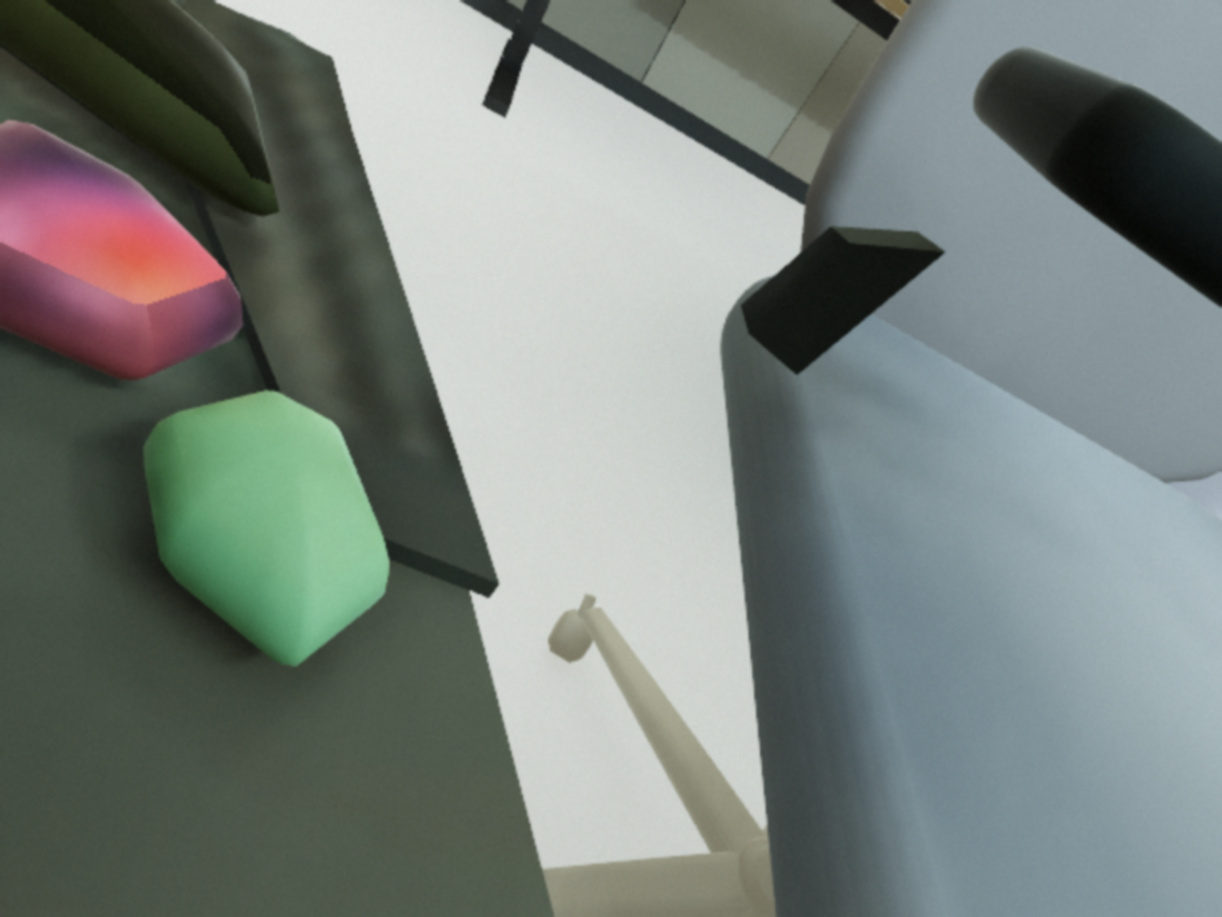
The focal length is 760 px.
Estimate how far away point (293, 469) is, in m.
0.103
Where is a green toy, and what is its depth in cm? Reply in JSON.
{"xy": [256, 545], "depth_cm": 9.9}
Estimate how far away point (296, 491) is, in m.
0.102
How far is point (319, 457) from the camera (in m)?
0.107
